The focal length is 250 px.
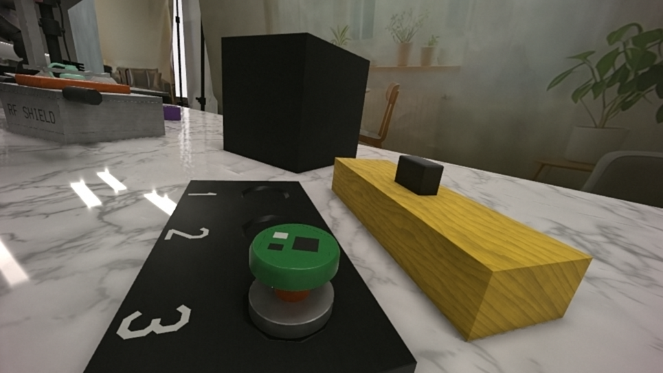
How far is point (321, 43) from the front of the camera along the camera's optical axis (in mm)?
268

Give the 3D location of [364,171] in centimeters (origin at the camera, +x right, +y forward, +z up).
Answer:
(2.6, 20.3, 1.2)

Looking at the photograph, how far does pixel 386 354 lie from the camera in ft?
0.27

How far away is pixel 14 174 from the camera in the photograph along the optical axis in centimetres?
20.3

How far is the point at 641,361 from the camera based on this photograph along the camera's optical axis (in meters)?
0.10

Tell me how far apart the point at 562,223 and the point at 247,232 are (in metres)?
0.28

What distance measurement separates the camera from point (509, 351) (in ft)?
0.32

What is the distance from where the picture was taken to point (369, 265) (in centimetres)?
14.1

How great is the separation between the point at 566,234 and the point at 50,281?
334 mm

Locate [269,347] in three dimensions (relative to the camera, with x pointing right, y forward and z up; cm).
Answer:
(-2.0, 7.9, -5.0)

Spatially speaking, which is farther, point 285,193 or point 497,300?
point 285,193

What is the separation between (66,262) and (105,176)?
136 millimetres

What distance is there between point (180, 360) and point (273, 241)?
4.1cm

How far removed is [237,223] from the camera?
152 mm

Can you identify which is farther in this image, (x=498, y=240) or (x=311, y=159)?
(x=311, y=159)

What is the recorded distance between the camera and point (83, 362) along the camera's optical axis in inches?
3.03

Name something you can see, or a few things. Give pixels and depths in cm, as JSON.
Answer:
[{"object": "black storage box", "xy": [317, 118], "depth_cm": 29.7}, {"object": "yellow block", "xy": [474, 248], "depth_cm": 10.3}, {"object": "green disc", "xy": [286, 267], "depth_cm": 7.7}]

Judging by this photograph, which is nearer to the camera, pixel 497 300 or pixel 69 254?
pixel 497 300
